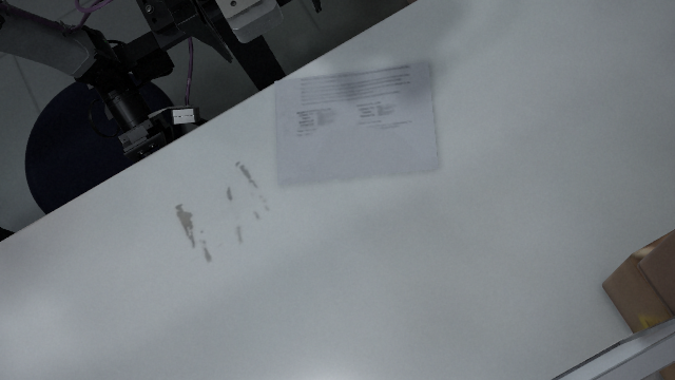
The distance between the lens and the spot at (158,118) is 121.3 centimetres.
The distance between the lens and the paper at (324,144) is 98.7 centimetres.
The photo places the spot at (385,193) at a depth of 95.6 centimetres.
Comparing how far the spot at (79,242) and the spot at (64,136) are from the camera, the nearer is the spot at (79,242).
The estimated depth of the spot at (620,160) from the camera is 91.2 centimetres.
